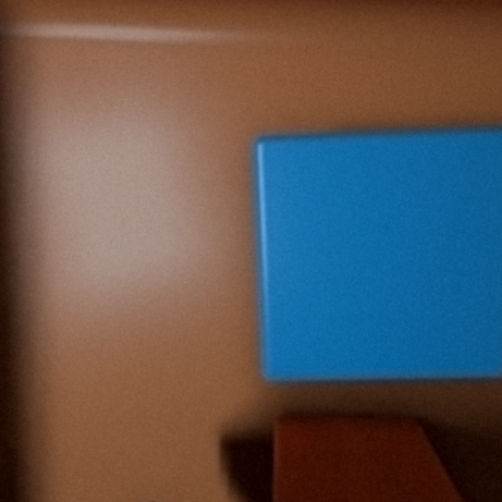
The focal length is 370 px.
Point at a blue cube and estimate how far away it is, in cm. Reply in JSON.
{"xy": [337, 290], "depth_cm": 4.3}
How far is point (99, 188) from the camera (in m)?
0.073
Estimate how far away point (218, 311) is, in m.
0.076
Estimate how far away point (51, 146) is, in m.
0.072
